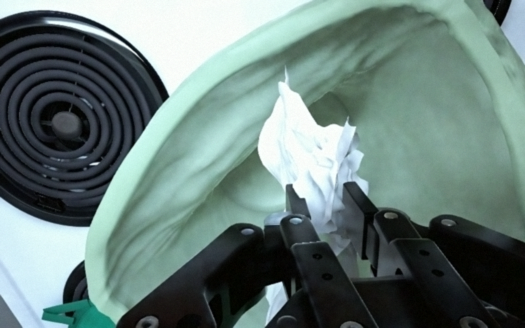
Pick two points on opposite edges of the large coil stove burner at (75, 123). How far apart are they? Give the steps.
True size ~ 19.0 cm
Edge pixels: (75, 38), (75, 206)
Size in the image = 206 - 38 = 168 px
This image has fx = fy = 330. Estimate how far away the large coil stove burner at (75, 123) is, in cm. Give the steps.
Depth = focal length * true size / size in the image = 330 * 19.0 / 168 = 37.3 cm
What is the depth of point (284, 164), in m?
0.180
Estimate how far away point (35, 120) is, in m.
0.363
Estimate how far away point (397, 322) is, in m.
0.078
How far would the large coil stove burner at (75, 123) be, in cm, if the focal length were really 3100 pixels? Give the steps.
Depth = focal length * true size / size in the image = 3100 * 19.0 / 168 = 350.6 cm
